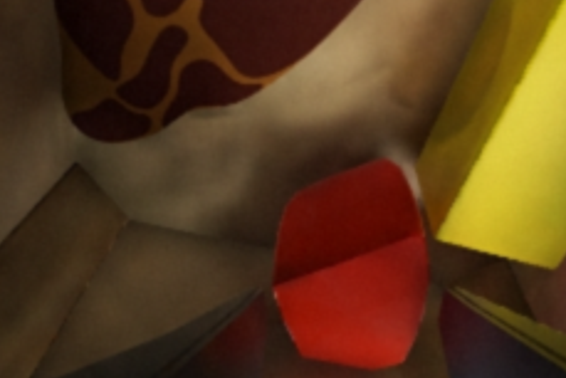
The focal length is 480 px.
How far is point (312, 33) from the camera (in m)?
0.098
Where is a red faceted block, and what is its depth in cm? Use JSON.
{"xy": [342, 277], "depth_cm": 9.2}
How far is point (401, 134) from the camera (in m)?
0.121
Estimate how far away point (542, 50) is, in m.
0.081
